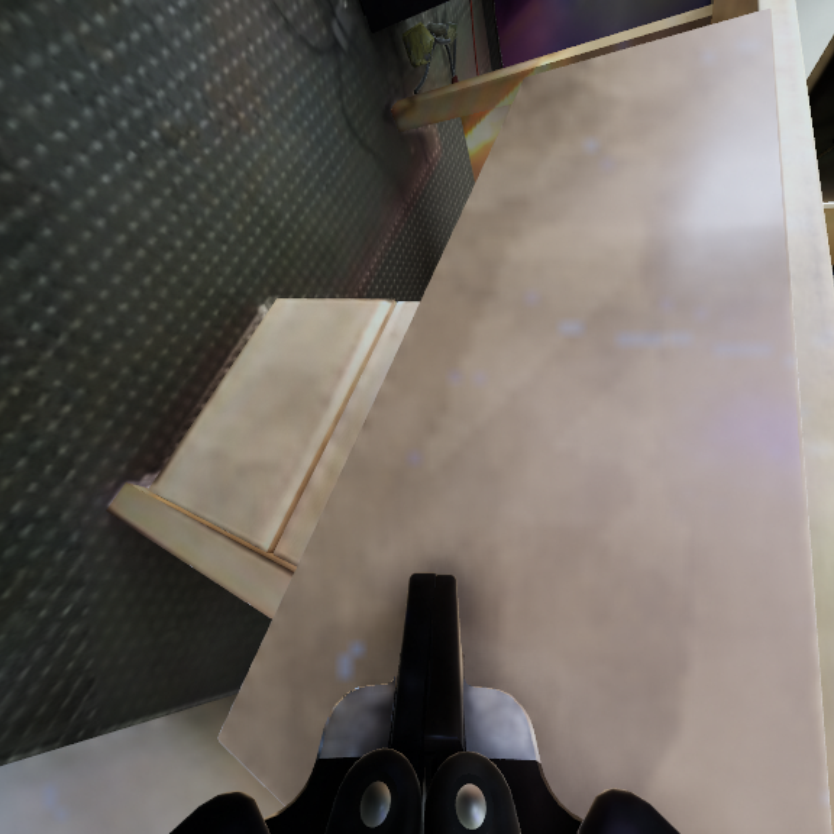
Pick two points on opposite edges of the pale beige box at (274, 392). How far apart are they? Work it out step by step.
True size ≈ 39.3 cm
Edges: (209, 522), (322, 298)
Apparent size = √((322 − 209)² + (522 − 298)²) = 251 px
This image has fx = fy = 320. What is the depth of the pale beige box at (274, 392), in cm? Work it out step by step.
Depth = focal length × true size / apparent size = 320 × 39.3 / 251 = 50.1 cm
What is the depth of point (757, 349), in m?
0.099
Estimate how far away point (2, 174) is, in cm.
37.5
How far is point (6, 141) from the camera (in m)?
0.374
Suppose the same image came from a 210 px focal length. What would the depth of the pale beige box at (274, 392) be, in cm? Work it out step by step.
Depth = focal length × true size / apparent size = 210 × 39.3 / 251 = 32.9 cm
